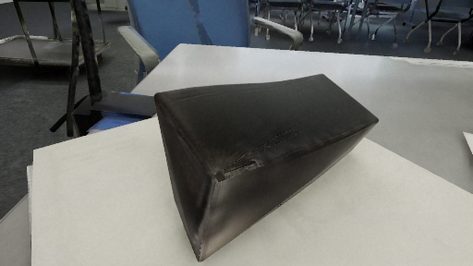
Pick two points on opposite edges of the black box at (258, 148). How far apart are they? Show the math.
Real size ≈ 6.7 cm
Edges: (213, 85), (293, 196)
Size in the image = sqrt((293 - 213)^2 + (196 - 85)^2) = 137 px
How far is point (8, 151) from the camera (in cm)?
136.4
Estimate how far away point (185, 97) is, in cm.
11.7
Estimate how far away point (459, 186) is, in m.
0.17
